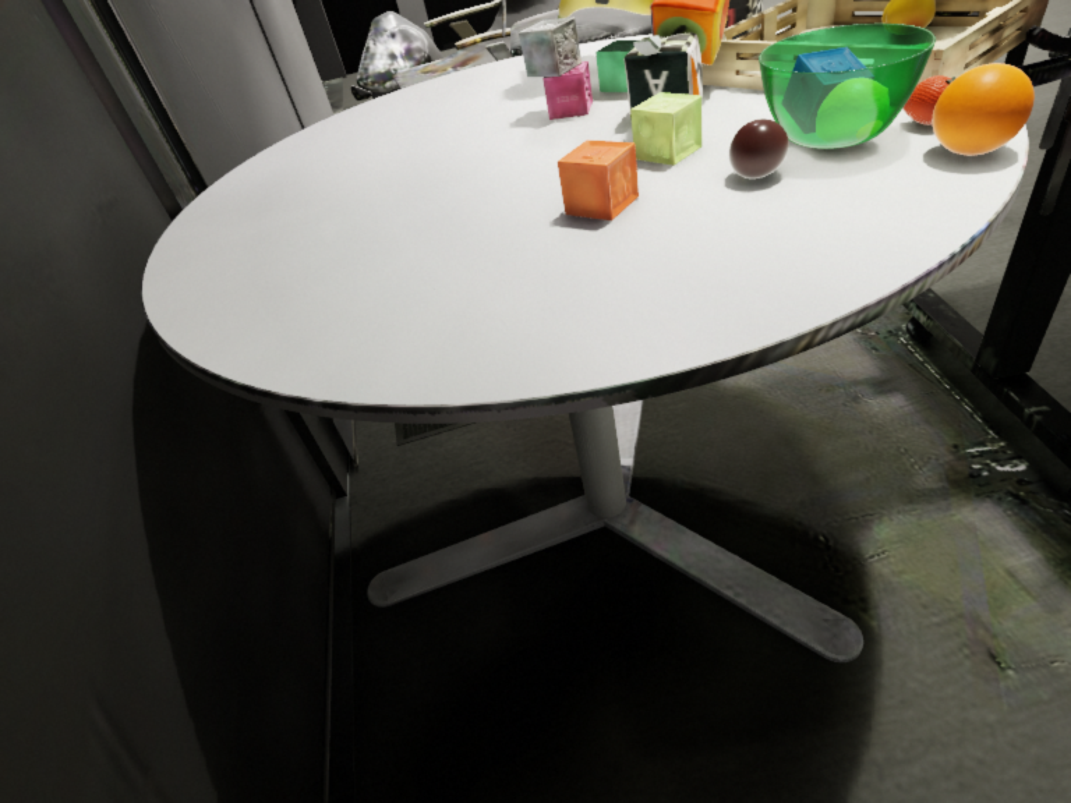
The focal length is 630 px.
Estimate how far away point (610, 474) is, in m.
1.15
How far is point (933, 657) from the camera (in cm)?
94.6
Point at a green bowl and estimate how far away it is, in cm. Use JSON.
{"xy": [887, 60], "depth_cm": 63.3}
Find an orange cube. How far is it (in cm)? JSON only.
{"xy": [598, 195], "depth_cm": 58.7}
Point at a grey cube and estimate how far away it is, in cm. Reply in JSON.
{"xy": [544, 50], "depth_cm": 80.0}
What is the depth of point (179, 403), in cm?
83.1
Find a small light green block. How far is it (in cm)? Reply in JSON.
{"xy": [661, 120], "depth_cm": 64.7}
